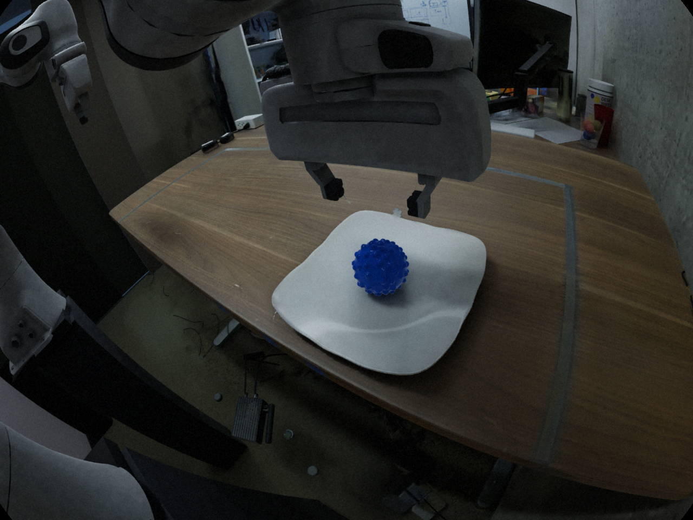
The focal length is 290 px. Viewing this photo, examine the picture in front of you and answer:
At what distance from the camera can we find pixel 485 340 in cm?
26.1

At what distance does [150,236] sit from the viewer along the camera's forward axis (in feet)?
1.844

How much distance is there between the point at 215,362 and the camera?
1.307 m

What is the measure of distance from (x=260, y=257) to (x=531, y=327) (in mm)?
371

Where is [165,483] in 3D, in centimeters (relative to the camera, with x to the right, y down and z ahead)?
(-20.6, 25.4, 21.6)

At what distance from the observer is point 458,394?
0.227 metres

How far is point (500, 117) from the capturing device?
2.976ft

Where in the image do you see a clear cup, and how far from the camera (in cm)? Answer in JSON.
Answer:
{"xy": [587, 127], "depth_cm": 62.3}

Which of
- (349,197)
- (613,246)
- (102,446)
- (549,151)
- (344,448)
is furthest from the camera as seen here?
(344,448)

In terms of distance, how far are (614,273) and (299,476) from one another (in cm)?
111.4

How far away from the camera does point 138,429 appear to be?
0.554 m

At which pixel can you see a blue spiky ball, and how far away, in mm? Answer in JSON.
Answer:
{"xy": [383, 260], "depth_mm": 292}

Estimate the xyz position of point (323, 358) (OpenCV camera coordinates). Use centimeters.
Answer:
(-2.3, 9.9, 28.1)

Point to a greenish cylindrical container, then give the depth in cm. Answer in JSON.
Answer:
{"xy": [563, 96], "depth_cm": 79.8}

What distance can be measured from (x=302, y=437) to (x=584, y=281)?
1.075 metres

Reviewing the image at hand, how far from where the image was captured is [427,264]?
34.3 cm

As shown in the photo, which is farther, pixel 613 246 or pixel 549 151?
pixel 549 151

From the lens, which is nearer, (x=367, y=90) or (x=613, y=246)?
(x=367, y=90)

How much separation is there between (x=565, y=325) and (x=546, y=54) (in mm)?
965

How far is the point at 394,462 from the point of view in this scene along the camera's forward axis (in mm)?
859
